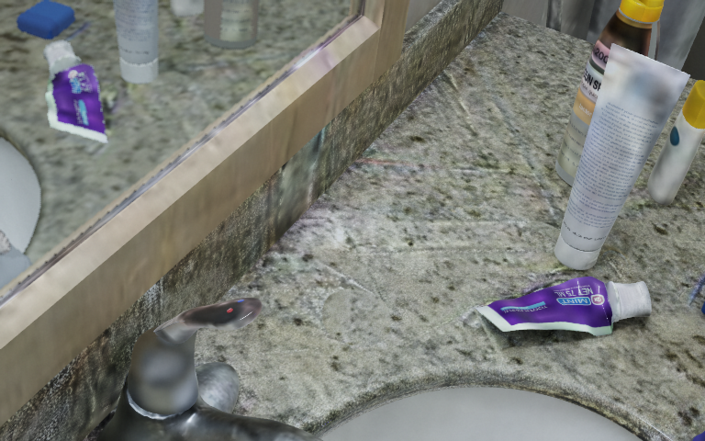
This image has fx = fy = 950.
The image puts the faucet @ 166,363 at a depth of 21.5 in.
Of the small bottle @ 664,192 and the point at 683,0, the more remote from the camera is the point at 683,0.
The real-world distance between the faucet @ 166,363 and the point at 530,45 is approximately 27.2 in.
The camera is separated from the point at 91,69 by 19.4 in.
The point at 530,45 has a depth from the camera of 43.0 in.
